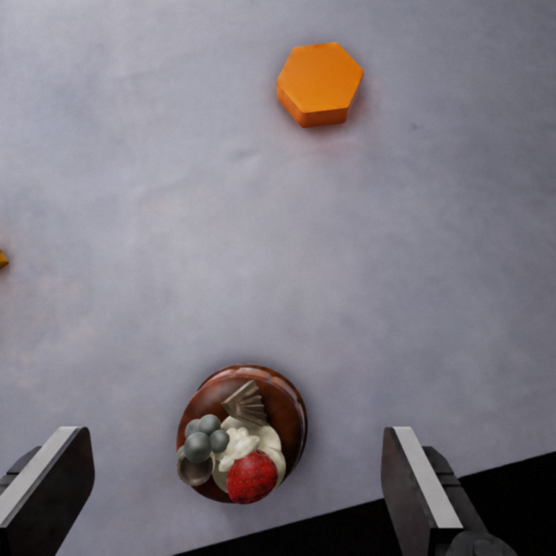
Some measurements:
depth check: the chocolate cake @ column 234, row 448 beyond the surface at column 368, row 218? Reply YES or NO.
NO
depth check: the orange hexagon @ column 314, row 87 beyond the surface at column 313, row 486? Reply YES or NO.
YES
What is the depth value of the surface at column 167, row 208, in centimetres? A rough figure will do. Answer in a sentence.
The z-distance from the camera to the surface at column 167, row 208 is 25 cm.
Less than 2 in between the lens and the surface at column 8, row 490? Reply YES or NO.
NO
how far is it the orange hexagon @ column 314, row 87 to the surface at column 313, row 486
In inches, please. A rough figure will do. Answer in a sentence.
The real-world distance between the orange hexagon @ column 314, row 87 and the surface at column 313, row 486 is approximately 9 in.
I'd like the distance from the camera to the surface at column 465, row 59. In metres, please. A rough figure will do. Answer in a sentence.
In this image, the depth of the surface at column 465, row 59 is roughly 0.26 m.
